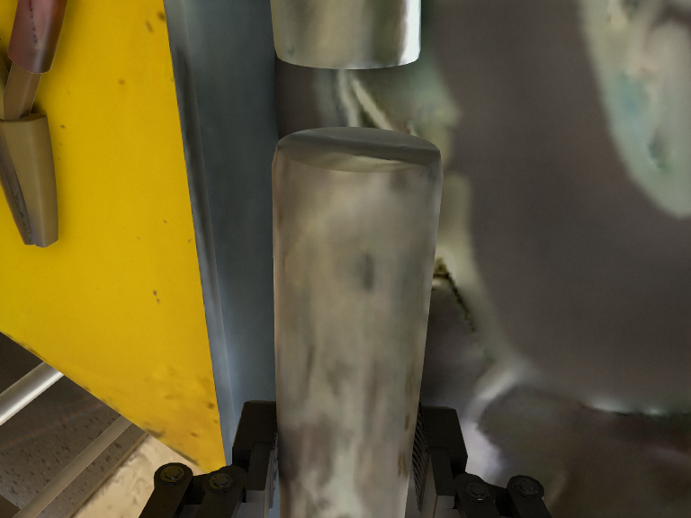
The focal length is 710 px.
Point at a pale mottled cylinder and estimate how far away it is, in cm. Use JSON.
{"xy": [339, 272], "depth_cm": 13.0}
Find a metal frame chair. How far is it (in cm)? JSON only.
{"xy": [58, 480], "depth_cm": 100.3}
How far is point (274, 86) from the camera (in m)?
0.177
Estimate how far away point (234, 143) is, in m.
0.170
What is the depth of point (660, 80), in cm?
14.2
